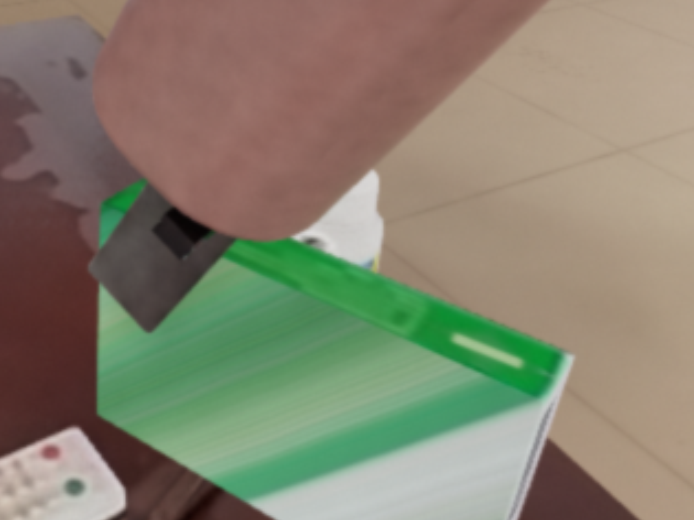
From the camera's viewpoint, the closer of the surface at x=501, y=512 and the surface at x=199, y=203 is the surface at x=199, y=203.
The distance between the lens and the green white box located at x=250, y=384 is 25.1 cm.
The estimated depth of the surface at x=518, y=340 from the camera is 22.8 cm.
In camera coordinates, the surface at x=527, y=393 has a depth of 21.3 cm.
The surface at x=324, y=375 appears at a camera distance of 23.7 cm.
